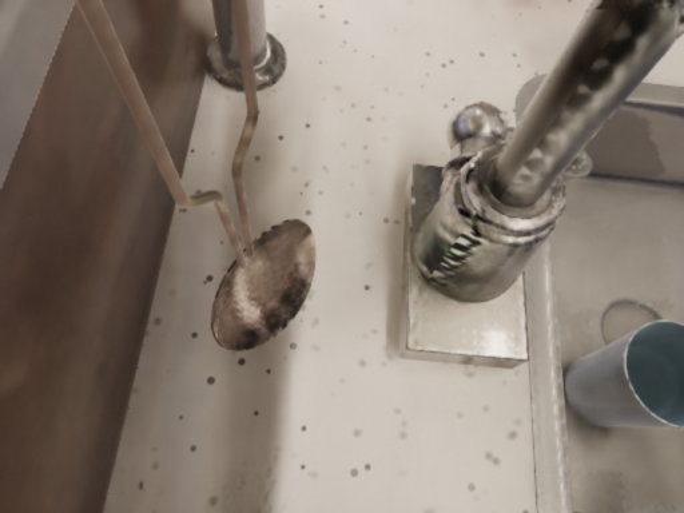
Of the hanging ladle near 265,266 and the spot at 440,247, which one is farther from the camera?
Options: the hanging ladle near 265,266 | the spot at 440,247
=> the spot at 440,247
What distance is there between the spot at 613,326 and the hanging ladle near 265,266?
Options: 43.5 centimetres | 131.0 centimetres | 75.5 centimetres | 25.0 centimetres
=> 25.0 centimetres
I want to know how far the faucet near 588,66 is from the camera.
Options: 5.1 centimetres | 1.1 centimetres | 2.4 centimetres | 11.0 centimetres
=> 11.0 centimetres
Is the spot at 466,282 further back in the scene than the spot at 4,314?
Options: Yes | No
=> Yes
Camera distance of the spot at 86,338?
Options: 16.4 centimetres | 28.6 centimetres | 49.7 centimetres
=> 16.4 centimetres
Between the faucet near 588,66 and the spot at 4,314, how far is it?
Options: 8.5 centimetres | 14.6 centimetres
=> 14.6 centimetres
